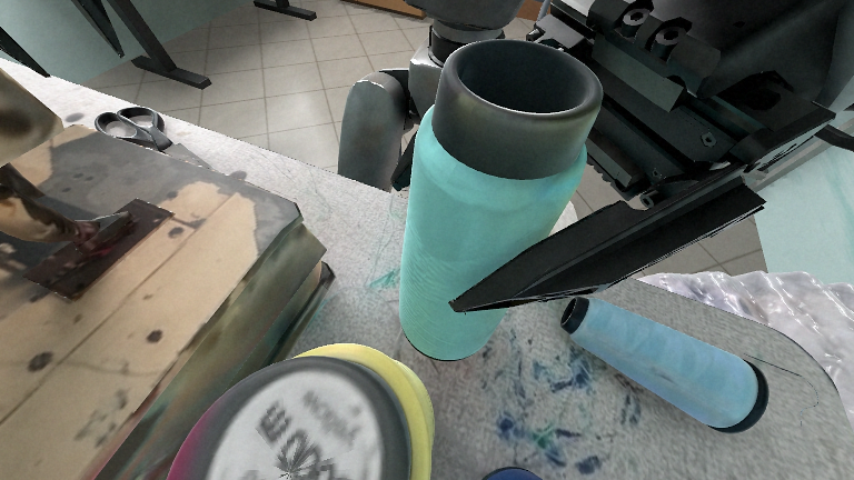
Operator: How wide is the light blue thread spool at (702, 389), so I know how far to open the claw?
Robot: about 4.6 cm
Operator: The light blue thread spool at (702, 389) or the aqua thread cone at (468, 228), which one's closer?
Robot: the aqua thread cone
